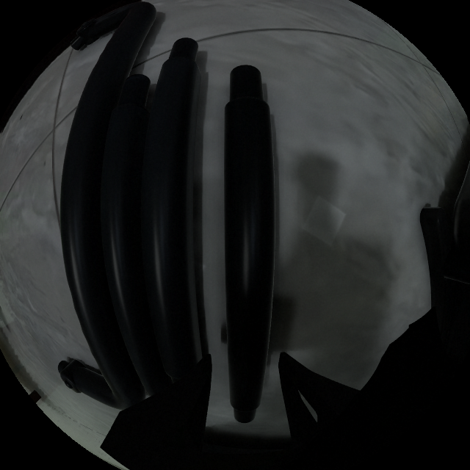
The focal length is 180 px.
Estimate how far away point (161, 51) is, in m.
0.098
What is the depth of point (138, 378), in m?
0.110
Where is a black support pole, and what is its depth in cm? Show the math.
Location: (241, 302)
Endpoints: (224, 243), (275, 243)
Span in pixels = 275 − 224 = 51 px
Real span ≈ 2.6 cm
Distance = focal length × real span ÷ span in pixels = 180 × 2.6 ÷ 51 = 9.2 cm
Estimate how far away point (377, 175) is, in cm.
10.8
